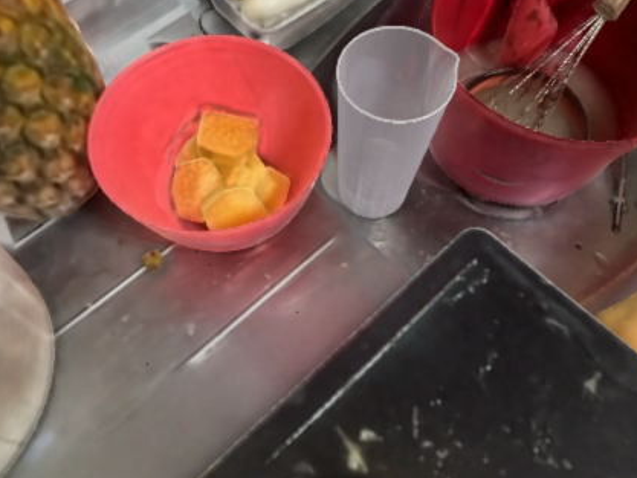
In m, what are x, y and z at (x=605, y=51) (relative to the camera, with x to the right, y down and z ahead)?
(0.267, -0.172, 0.521)

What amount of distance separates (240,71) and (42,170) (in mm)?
136

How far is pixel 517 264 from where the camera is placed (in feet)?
1.11

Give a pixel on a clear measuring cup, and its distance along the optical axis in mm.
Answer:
(416, 72), 437 mm

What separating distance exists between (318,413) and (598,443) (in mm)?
154

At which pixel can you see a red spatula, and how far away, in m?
(523, 43), 0.512 m

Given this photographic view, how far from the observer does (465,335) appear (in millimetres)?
316

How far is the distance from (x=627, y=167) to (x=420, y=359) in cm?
36.3

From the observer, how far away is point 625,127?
0.50 m

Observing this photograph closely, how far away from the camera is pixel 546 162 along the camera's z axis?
425 mm

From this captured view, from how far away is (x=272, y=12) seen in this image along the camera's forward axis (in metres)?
0.43

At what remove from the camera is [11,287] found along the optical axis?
28.5 centimetres

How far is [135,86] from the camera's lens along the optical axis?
0.34 metres

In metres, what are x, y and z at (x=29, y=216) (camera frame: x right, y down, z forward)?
(-0.183, -0.013, 0.341)

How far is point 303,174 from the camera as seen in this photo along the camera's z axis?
35.9 centimetres

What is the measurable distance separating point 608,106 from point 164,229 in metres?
0.44
